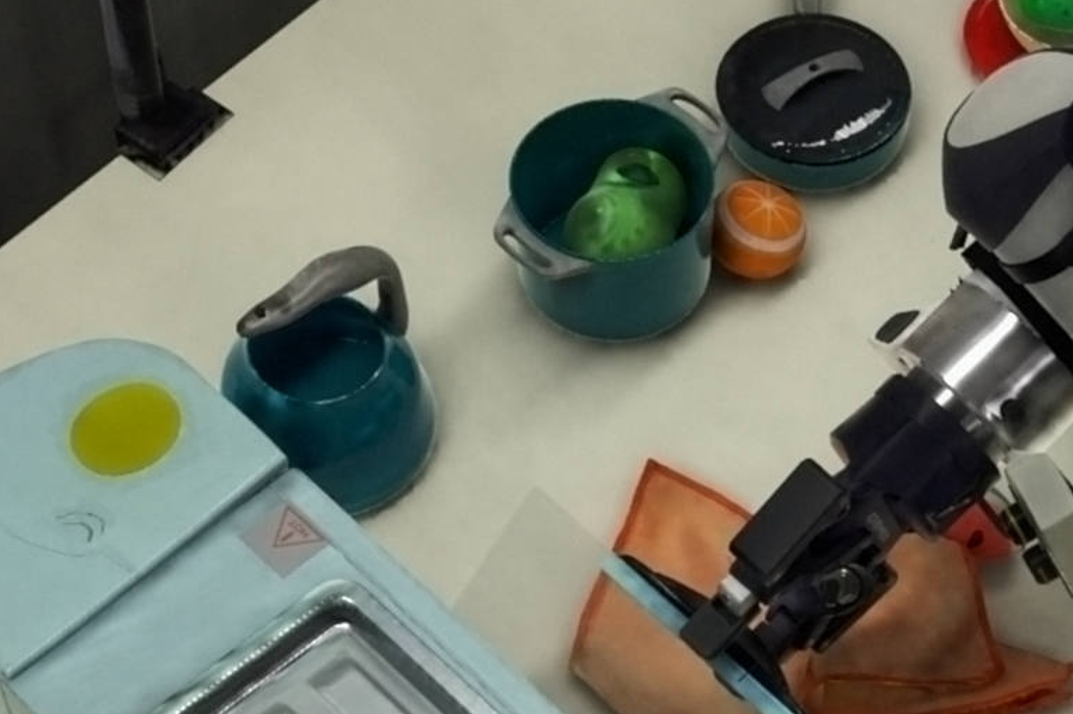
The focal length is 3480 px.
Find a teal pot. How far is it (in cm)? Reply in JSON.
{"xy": [561, 158], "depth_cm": 196.5}
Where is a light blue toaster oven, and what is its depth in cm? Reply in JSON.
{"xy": [556, 627], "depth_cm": 173.9}
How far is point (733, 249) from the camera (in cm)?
194.8
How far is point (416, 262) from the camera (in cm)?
198.2
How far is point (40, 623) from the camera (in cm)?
161.1
